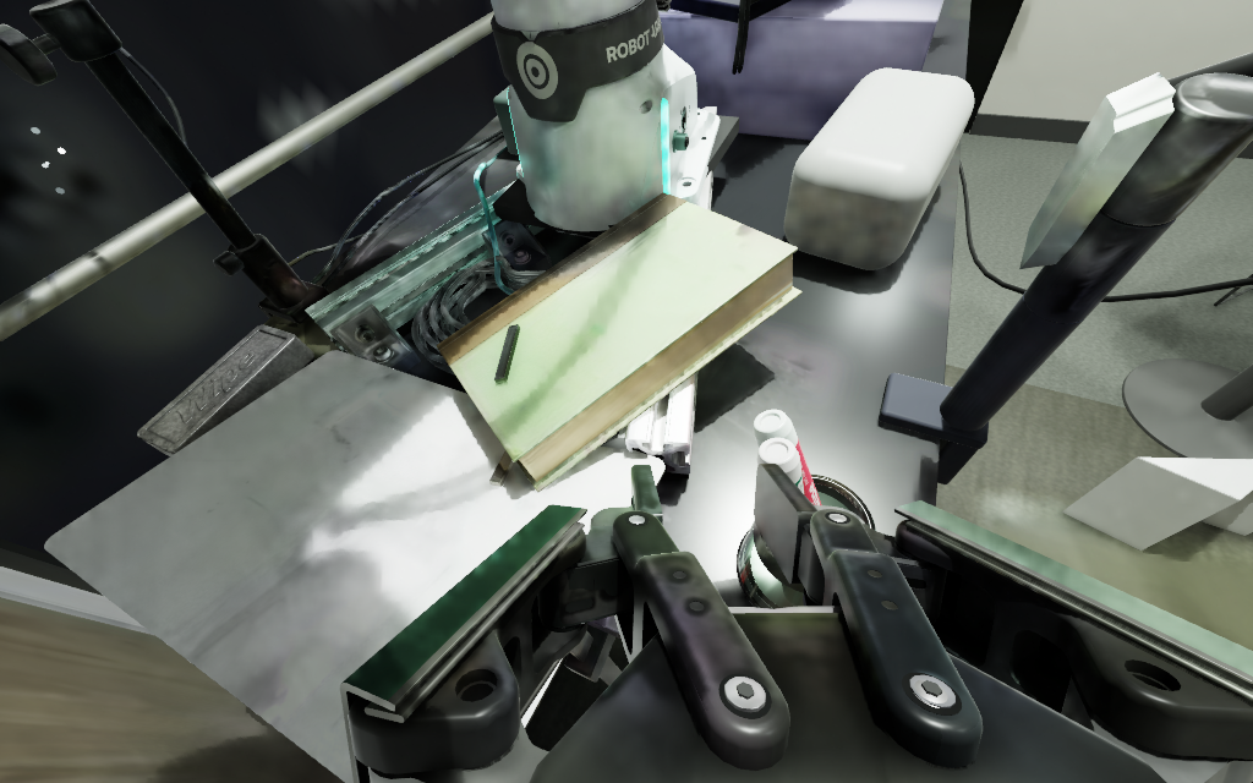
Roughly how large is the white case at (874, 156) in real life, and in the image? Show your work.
Real size: about 18.5 cm
Opposite edges: (823, 257), (919, 72)
Size in pixels = sqrt((919 - 823)^2 + (257 - 72)^2) = 208 px
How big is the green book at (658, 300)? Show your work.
Real size: about 21.5 cm
Opposite edges: (485, 420), (758, 231)
Size in pixels = sqrt((758 - 485)^2 + (420 - 231)^2) = 332 px
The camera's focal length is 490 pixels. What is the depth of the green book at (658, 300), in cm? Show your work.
Distance = focal length * real size / size in pixels = 490 * 21.5 / 332 = 31.7 cm
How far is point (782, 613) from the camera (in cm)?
9.1
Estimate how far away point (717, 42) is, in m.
0.54
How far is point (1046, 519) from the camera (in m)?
1.20
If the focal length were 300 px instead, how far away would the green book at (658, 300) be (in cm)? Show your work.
Distance = focal length * real size / size in pixels = 300 * 21.5 / 332 = 19.4 cm
